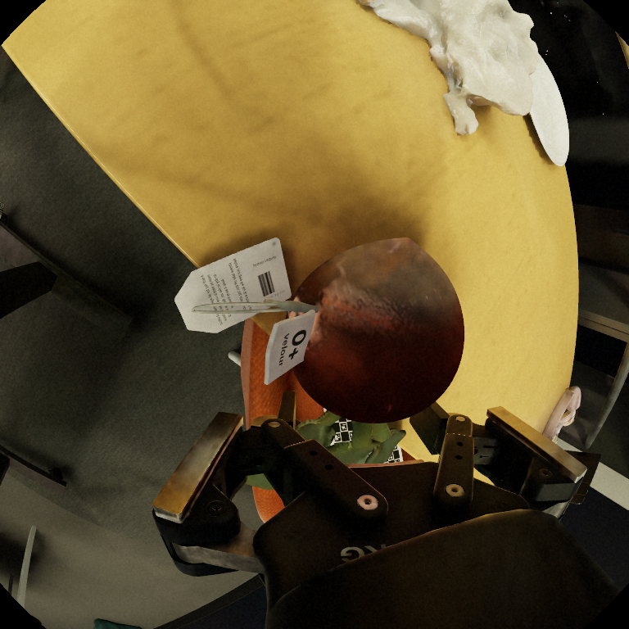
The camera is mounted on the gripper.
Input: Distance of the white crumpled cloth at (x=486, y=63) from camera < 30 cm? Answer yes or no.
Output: yes
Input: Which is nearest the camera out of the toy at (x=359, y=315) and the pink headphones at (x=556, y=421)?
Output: That would be the toy.
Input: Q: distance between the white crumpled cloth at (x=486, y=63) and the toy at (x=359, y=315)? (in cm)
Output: Estimated: 19.3 cm.
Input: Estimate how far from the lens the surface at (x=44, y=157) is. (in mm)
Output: Approximately 474 mm.
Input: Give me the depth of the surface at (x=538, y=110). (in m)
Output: 0.206 m or so.
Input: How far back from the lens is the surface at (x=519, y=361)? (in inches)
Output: It's about 11.9 in away.
